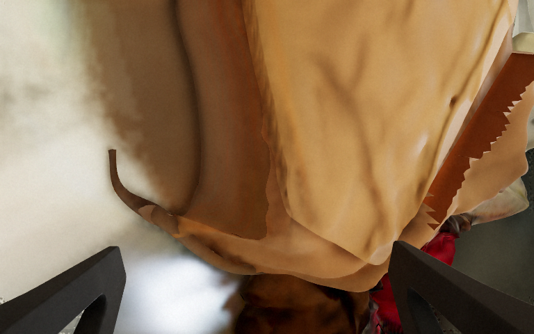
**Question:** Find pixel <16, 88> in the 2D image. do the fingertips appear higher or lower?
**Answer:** Lower.

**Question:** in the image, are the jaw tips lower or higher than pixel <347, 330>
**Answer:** Higher.

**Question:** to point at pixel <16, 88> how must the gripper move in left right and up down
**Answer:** 10.6 cm left; 3.9 cm up.

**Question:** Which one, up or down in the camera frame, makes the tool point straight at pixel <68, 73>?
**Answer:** Up.

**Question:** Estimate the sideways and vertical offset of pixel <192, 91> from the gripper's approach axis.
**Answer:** 4.0 cm left; 2.1 cm up.

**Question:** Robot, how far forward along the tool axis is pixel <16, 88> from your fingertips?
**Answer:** 6.9 cm.

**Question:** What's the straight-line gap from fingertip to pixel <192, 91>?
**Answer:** 13.5 cm.

